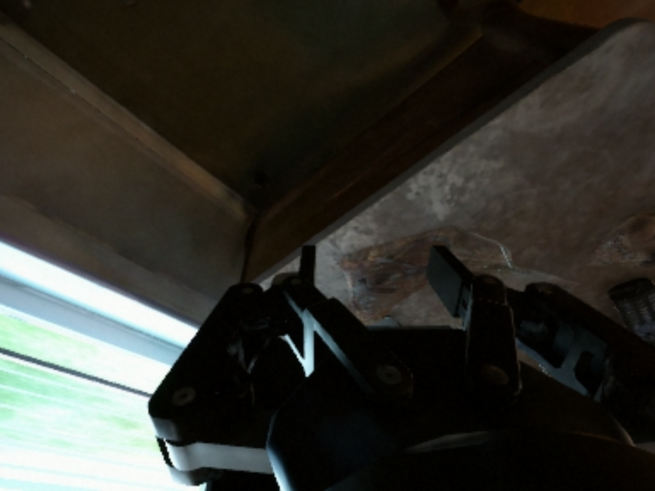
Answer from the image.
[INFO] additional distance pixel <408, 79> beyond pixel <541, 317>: 62.8 cm
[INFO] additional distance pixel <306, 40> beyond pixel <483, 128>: 41.1 cm
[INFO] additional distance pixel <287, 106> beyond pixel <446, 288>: 63.8 cm
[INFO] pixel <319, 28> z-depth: 67.2 cm
